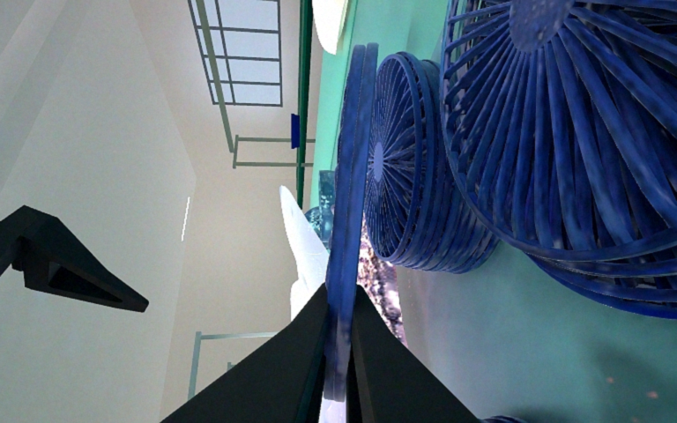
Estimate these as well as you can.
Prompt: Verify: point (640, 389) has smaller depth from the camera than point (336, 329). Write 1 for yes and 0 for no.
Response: 0

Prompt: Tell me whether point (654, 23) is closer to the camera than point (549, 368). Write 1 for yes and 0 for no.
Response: 1

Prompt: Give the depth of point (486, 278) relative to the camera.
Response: ~0.219 m

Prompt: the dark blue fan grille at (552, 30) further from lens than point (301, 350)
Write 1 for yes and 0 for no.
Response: 1

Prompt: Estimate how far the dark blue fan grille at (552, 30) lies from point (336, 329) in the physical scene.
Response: ~0.098 m

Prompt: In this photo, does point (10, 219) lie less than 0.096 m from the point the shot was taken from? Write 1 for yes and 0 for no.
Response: 0

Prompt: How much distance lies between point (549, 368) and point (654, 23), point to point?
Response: ~0.146 m

